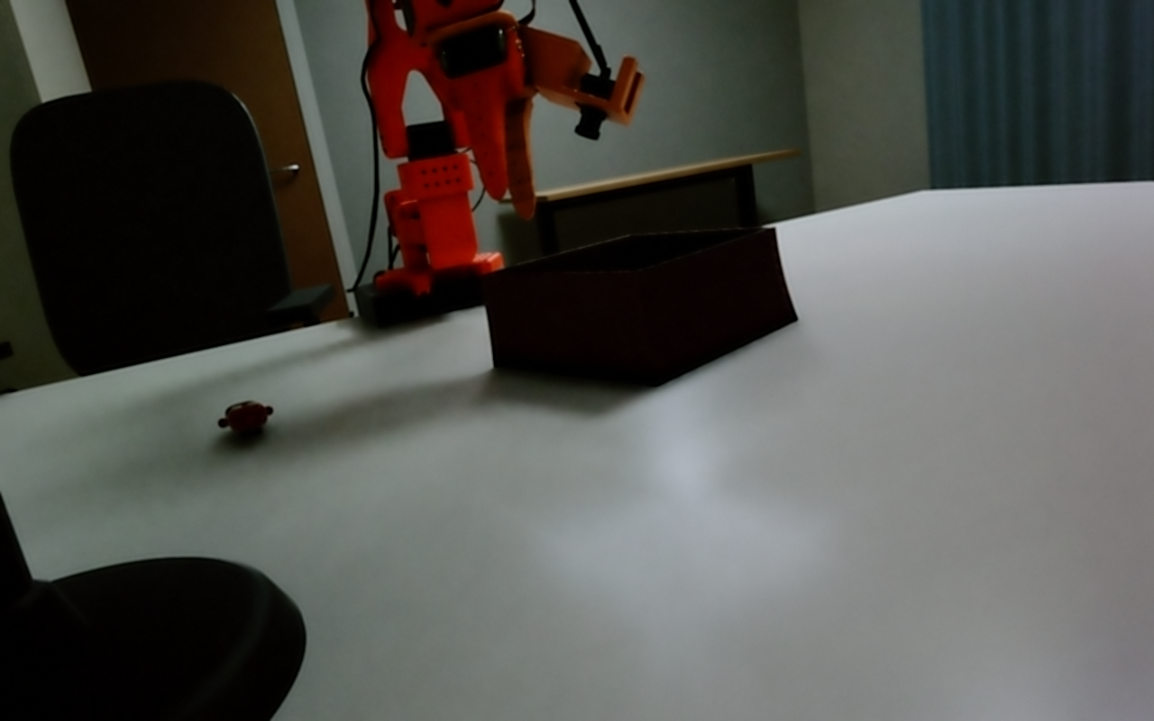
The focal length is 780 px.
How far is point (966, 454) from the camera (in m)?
0.23
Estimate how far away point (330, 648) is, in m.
0.19
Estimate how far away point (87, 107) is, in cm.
148.4
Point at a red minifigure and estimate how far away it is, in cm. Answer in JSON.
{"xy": [250, 412], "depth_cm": 36.6}
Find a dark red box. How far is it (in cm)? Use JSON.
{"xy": [692, 279], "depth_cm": 36.6}
